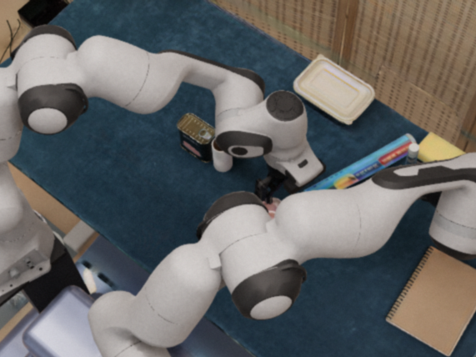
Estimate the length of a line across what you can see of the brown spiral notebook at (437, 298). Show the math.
Physical size ≈ 15.2 cm
Edge pixels: (408, 282), (471, 318)
Apparent size = √((471 − 408)² + (318 − 282)²) = 73 px
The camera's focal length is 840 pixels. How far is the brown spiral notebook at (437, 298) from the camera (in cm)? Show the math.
Distance from the camera = focal length × physical size ÷ apparent size = 840 × 15.2 ÷ 73 = 174.9 cm
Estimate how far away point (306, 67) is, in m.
2.12
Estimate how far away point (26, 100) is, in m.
1.44
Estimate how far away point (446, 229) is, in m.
1.43
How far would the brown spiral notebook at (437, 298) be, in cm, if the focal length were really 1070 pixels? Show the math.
Distance from the camera = focal length × physical size ÷ apparent size = 1070 × 15.2 ÷ 73 = 222.8 cm
